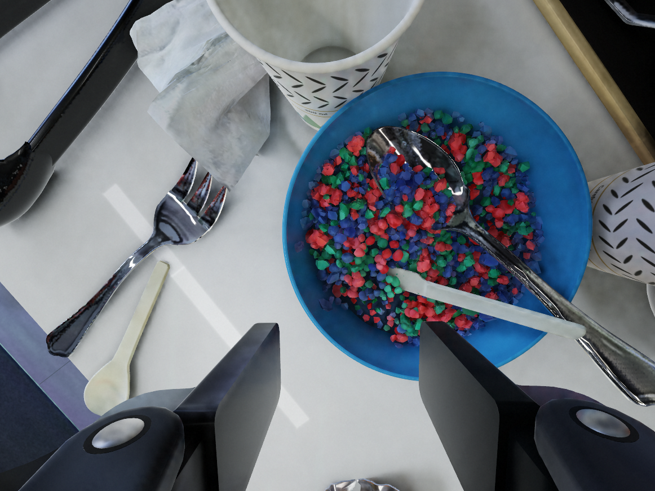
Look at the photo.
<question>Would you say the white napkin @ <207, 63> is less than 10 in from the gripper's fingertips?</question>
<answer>yes</answer>
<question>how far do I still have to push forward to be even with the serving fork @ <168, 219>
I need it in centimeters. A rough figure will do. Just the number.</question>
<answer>15</answer>
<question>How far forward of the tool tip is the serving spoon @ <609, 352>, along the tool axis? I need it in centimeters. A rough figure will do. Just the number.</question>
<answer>7</answer>
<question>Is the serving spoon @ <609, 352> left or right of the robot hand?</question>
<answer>right</answer>
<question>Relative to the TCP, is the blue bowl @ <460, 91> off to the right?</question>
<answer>yes</answer>
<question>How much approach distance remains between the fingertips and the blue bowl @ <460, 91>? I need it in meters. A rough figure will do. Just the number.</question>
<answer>0.09</answer>
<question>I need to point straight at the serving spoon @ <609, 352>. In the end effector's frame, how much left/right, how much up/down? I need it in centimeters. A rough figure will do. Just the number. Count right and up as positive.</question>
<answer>(14, -3)</answer>
